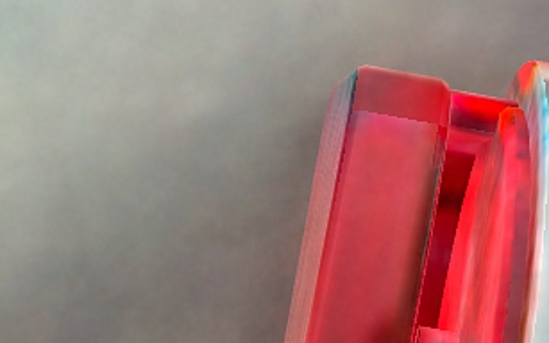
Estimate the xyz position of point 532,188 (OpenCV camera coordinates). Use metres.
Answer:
(0.027, 0.002, 0.121)

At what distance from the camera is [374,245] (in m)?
0.13

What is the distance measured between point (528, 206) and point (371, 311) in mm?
23

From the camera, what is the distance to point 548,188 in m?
0.11

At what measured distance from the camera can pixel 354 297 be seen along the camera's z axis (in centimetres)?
13.2

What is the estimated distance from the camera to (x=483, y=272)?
131mm

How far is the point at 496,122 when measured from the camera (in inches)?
5.63

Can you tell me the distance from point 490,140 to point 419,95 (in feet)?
0.05

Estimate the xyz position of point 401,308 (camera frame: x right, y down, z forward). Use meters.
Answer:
(0.014, 0.015, 0.132)

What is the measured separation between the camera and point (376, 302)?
0.434 feet

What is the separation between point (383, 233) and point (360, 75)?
19 mm

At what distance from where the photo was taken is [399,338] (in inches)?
5.20

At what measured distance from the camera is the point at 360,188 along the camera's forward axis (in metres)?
0.13

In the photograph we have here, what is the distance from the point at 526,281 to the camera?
0.11 metres

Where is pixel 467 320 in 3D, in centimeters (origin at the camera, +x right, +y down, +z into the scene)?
(2.3, 1.8, 13.9)

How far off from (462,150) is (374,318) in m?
0.06
